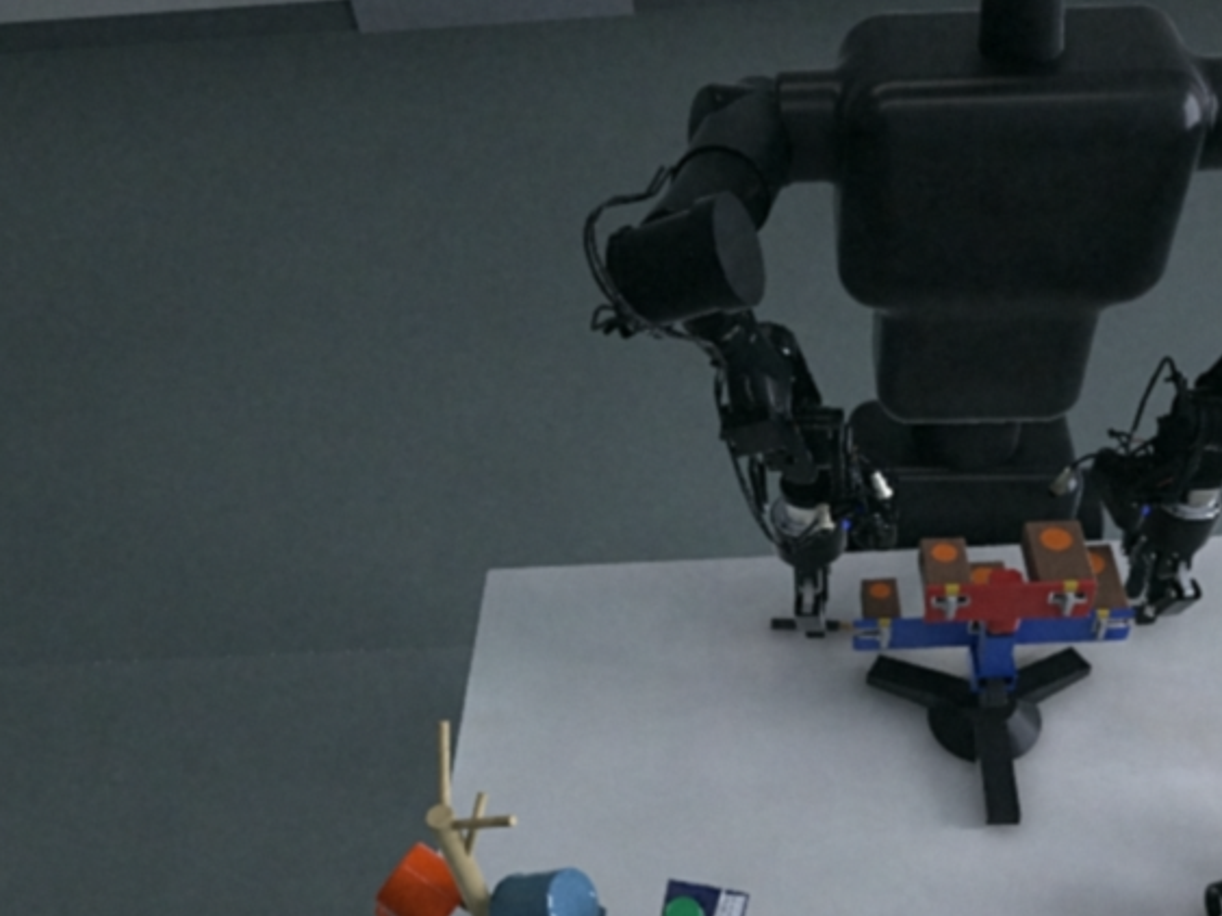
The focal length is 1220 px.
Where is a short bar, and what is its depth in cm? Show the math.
Pixel: (1010, 593)
Endpoints: (925, 601), (1091, 601)
Size in pixels = 1091 - 925 = 166 px
Actual size ~ 14.8 cm
Depth = focal length * actual size / size in pixels = 1220 * 14.8 / 166 = 108.8 cm
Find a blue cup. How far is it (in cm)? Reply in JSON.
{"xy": [565, 893], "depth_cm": 97.0}
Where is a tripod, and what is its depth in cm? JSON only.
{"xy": [977, 734], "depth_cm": 120.0}
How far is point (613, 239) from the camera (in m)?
0.945
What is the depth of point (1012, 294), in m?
1.166
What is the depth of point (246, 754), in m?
2.208
